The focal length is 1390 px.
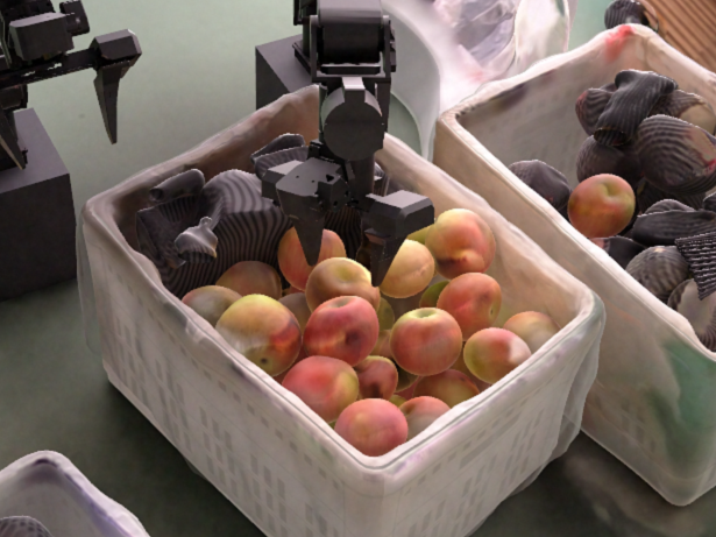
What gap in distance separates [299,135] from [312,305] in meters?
0.235

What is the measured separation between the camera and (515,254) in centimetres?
154.3

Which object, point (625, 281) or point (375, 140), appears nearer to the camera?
point (375, 140)

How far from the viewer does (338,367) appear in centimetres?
142.4

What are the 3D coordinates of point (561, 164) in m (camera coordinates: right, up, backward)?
(0.283, 0.144, -1.931)

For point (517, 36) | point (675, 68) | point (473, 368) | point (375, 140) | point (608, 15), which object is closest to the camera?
point (375, 140)

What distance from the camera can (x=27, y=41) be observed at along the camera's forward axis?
125.5 cm

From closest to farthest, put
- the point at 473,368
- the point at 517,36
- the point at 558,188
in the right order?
the point at 473,368 → the point at 558,188 → the point at 517,36

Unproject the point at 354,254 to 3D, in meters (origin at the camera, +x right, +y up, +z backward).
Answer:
(-0.004, 0.017, -1.676)

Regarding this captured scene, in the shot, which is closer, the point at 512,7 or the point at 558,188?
the point at 558,188

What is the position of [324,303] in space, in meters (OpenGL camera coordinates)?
(-0.036, -0.037, -1.471)

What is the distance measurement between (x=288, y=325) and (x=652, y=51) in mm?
689

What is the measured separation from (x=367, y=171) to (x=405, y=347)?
0.200m

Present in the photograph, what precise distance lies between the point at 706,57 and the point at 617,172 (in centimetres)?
59.5

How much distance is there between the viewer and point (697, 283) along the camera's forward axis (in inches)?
59.76

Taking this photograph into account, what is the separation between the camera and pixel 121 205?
1.566m

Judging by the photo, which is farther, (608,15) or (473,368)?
(608,15)

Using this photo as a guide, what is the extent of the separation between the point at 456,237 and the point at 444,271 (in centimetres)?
4.3

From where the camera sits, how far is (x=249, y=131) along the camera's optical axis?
5.455ft

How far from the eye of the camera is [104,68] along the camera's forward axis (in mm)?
1326

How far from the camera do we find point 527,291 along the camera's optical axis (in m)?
1.542

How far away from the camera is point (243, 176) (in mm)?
1579

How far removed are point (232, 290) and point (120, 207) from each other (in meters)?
0.169
